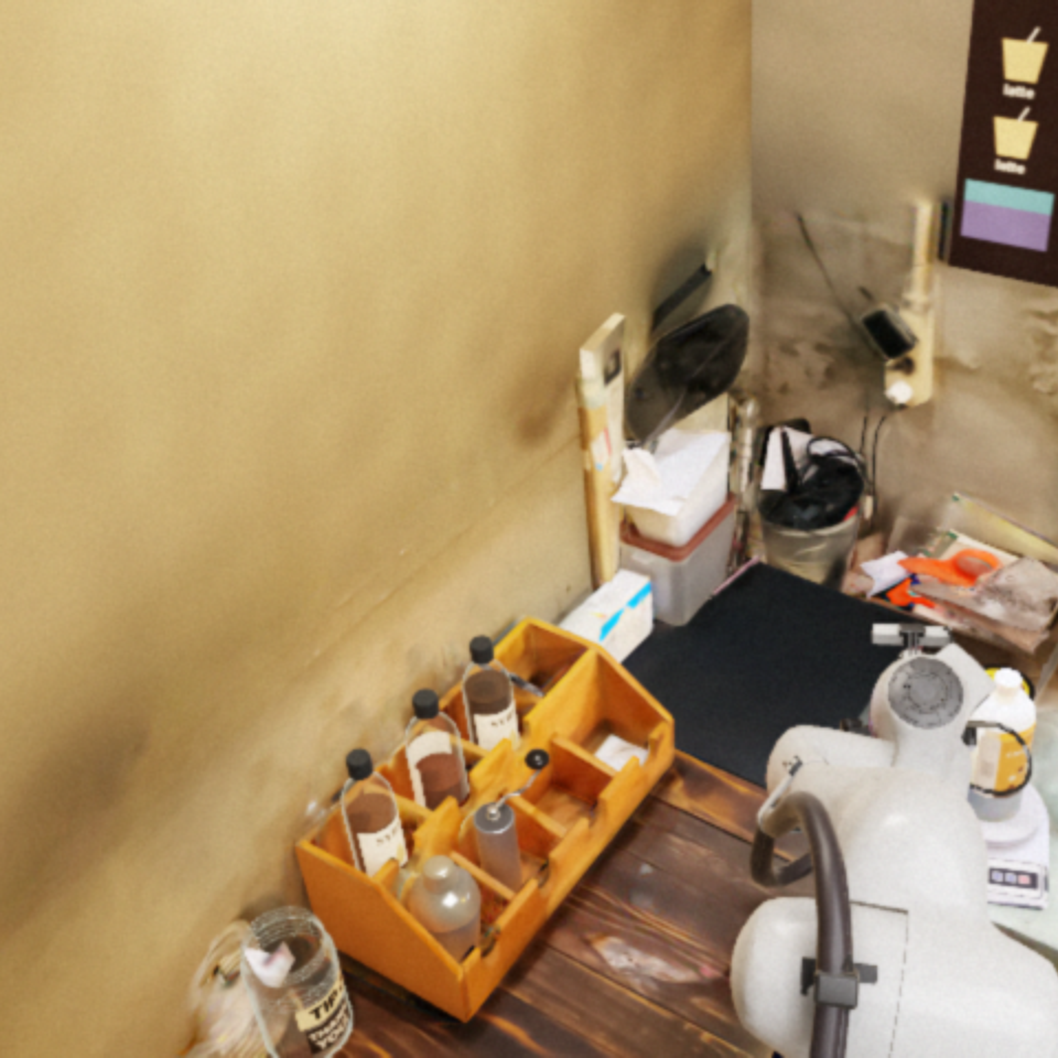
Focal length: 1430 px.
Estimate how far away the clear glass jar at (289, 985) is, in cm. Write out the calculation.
Real size: about 10.2 cm
Endpoints: (249, 997), (341, 972)
Size in the image = sqrt((341 - 249)^2 + (997 - 972)^2) = 95 px
Depth = focal length * real size / size in the image = 1430 * 10.2 / 95 = 153.5 cm
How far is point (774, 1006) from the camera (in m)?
0.952
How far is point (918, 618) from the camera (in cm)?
210.2
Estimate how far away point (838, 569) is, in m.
2.266
